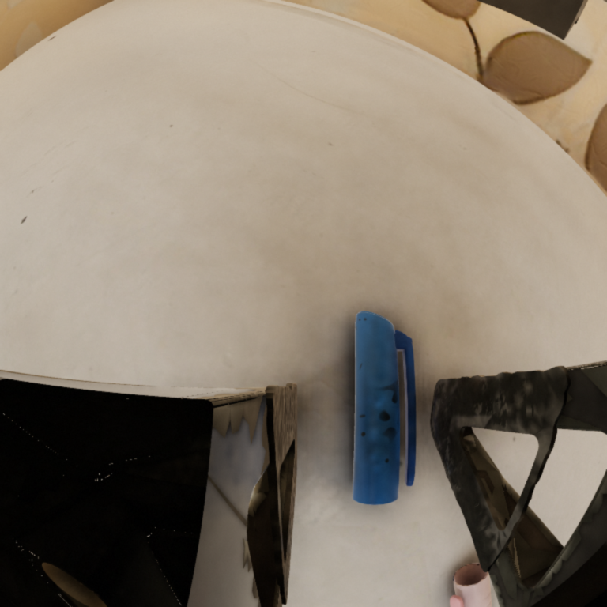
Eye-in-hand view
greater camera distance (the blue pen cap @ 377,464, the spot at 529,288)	spot at 529,288
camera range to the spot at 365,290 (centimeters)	10.0
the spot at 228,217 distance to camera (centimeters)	10.3
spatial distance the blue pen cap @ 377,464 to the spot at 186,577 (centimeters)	5.9
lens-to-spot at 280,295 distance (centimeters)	9.6
